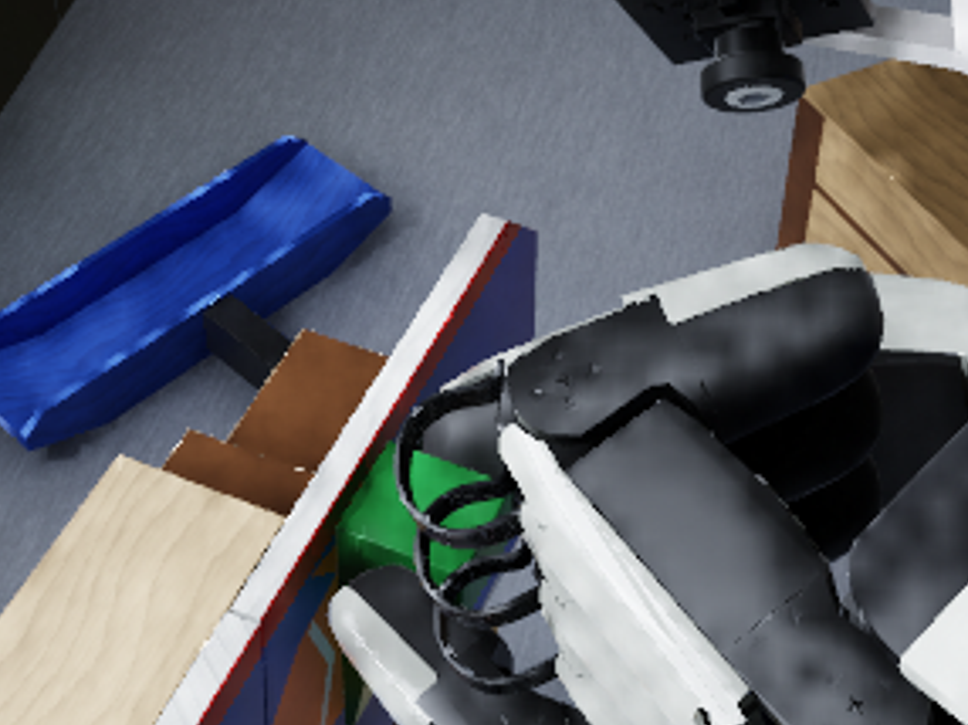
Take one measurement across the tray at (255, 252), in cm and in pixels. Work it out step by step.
Physical size ≈ 14.5 cm
Opposite edges: (3, 426), (382, 193)
Size in pixels = √((382 - 3)² + (426 - 193)²) = 445 px
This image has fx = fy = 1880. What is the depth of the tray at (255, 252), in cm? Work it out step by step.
Depth = focal length × physical size / size in pixels = 1880 × 14.5 / 445 = 61.3 cm
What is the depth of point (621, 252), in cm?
61.2
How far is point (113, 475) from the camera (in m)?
0.331
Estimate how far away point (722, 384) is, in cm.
24.4
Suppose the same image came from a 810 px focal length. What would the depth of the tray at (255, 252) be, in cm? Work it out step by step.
Depth = focal length × physical size / size in pixels = 810 × 14.5 / 445 = 26.4 cm
